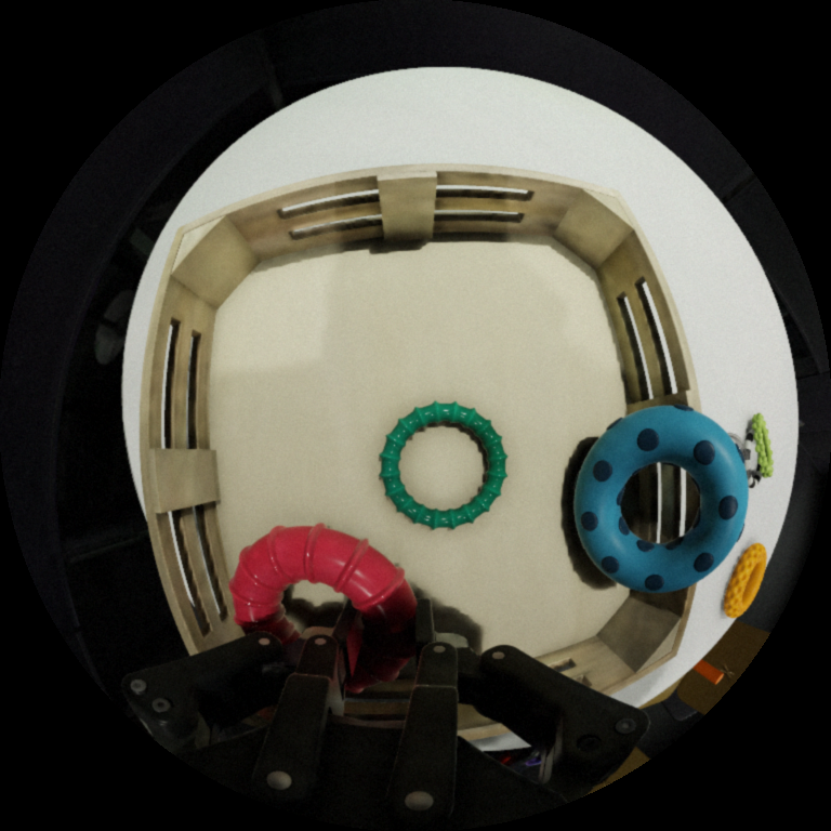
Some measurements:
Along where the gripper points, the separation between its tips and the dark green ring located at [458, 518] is 1.0 centimetres.
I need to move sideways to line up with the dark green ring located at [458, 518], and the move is 3.2 centimetres to the right.
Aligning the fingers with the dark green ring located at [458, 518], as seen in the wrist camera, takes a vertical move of 4.8 centimetres up.
